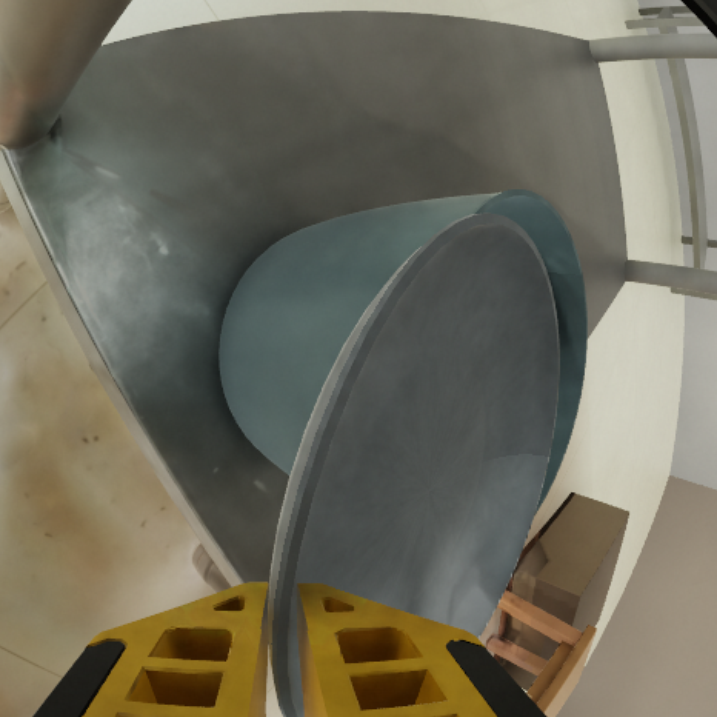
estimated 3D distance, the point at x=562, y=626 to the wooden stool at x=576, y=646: 7.0 centimetres
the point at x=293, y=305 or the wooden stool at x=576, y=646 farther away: the wooden stool at x=576, y=646
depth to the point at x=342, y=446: 10.9 centimetres
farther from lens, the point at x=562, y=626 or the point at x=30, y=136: the point at x=562, y=626
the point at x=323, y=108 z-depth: 28.5 centimetres
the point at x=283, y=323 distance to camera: 20.1 centimetres
